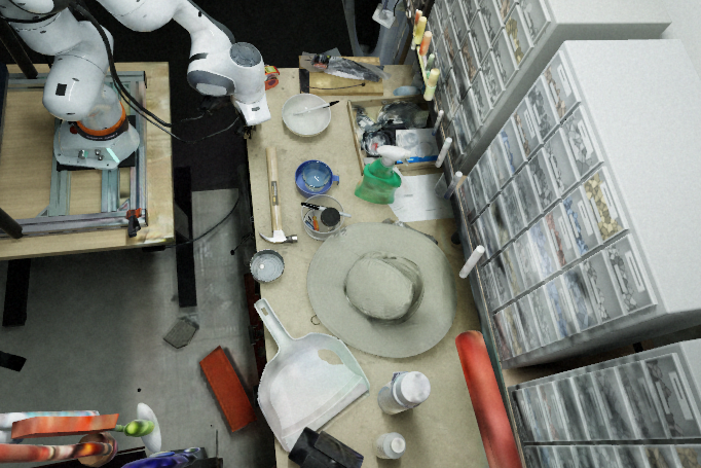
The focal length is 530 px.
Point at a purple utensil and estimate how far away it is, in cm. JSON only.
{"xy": [159, 465], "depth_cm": 76.4}
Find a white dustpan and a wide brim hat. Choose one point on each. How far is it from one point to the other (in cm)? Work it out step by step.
White dustpan: at (285, 384), depth ≈ 127.7 cm
Wide brim hat: at (385, 300), depth ≈ 127.2 cm
Offset in the image plane ≈ 31.3 cm
Depth offset = 127.7 − 127.2 = 0.5 cm
Straight-line distance = √(offset in the image plane² + depth offset²) = √(31.3² + 0.5²) = 31.3 cm
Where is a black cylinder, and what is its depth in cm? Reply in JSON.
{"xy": [311, 458], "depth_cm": 113.9}
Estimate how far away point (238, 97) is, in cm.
130.9
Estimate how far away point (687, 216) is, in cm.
54.4
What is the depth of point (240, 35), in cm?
287.2
